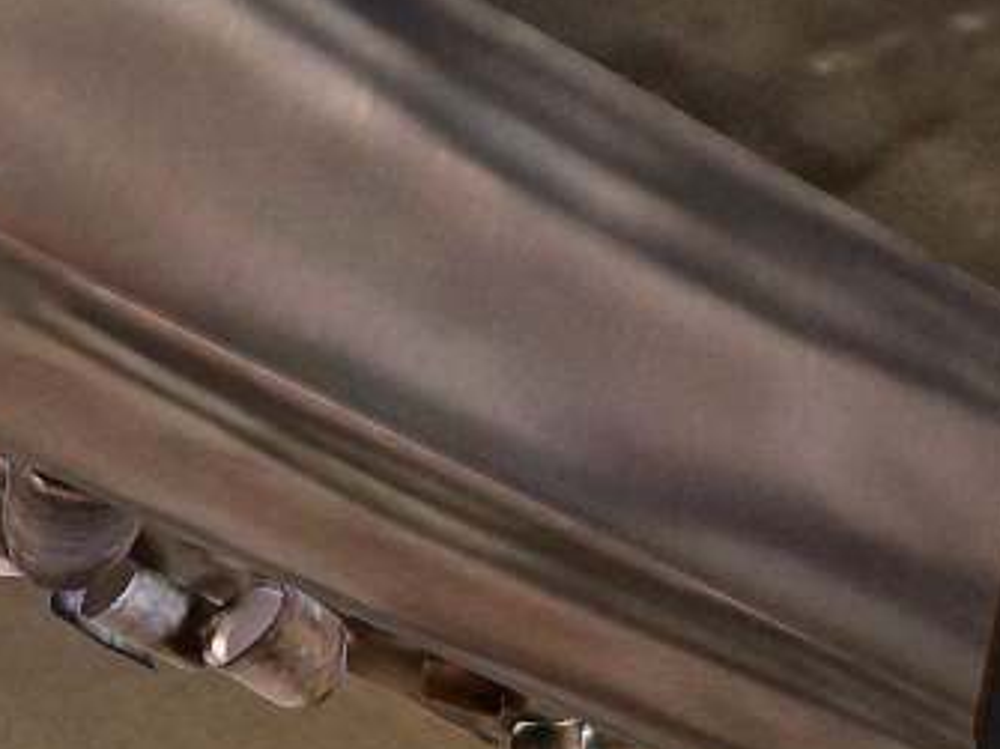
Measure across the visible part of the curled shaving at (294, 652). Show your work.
Physical size ≈ 2.6 cm
Opposite edges: (220, 608), (341, 680)
Size in pixels = √((341 - 220)² + (680 - 608)²) = 141 px
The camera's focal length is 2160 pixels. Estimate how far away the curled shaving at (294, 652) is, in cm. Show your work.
Depth = focal length × physical size / size in pixels = 2160 × 2.6 / 141 = 39.8 cm
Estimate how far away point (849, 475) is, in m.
0.26
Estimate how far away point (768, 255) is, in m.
0.26
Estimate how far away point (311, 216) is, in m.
0.23
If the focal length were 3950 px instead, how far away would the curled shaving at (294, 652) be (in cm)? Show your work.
Depth = focal length × physical size / size in pixels = 3950 × 2.6 / 141 = 72.8 cm
